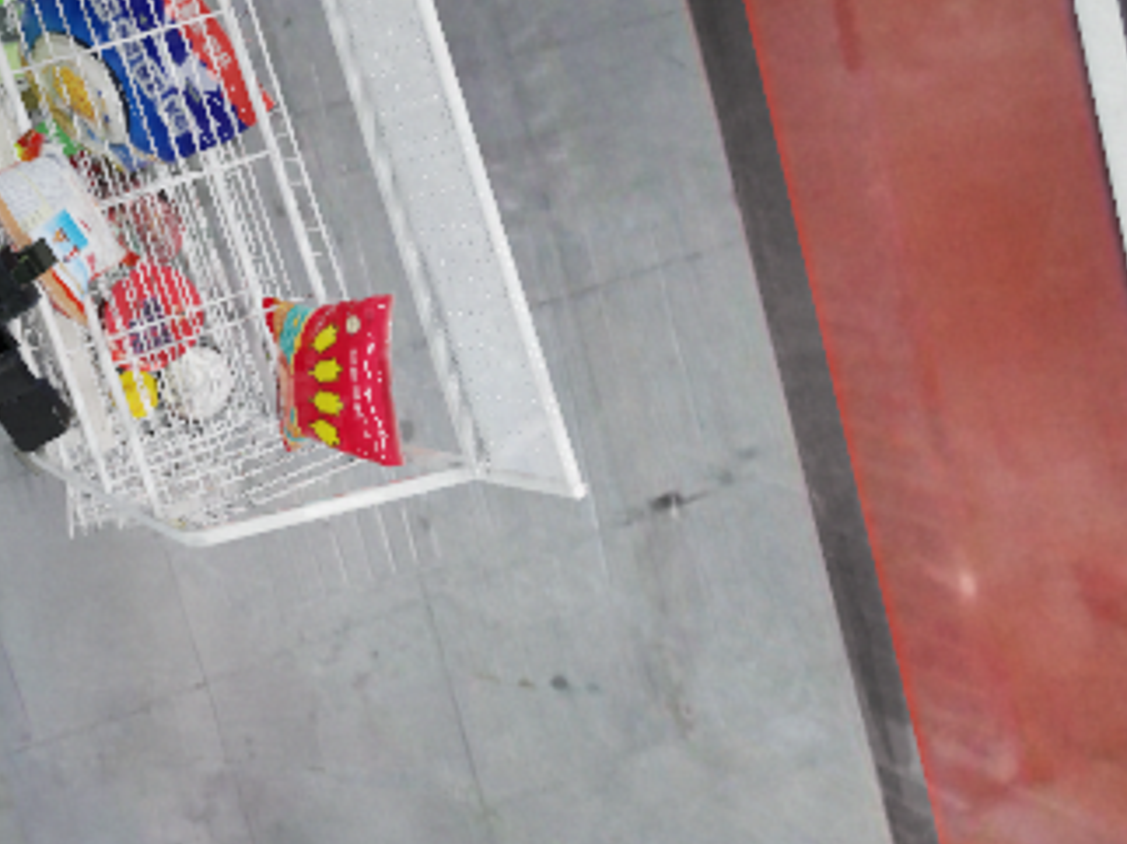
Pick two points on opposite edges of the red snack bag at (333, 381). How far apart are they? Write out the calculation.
Real span ≈ 15.4 cm
Edges: (328, 304), (338, 451)
Span in pixels = √((338 - 328)² + (451 - 304)²) = 147 px
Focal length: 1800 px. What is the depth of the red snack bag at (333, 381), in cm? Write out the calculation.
Depth = focal length · real span / span in pixels = 1800 · 15.4 / 147 = 188.6 cm
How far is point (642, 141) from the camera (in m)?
3.157
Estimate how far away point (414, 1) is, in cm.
149.2
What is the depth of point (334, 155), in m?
2.956
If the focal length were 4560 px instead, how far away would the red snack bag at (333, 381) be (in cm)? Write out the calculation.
Depth = focal length · real span / span in pixels = 4560 · 15.4 / 147 = 477.7 cm
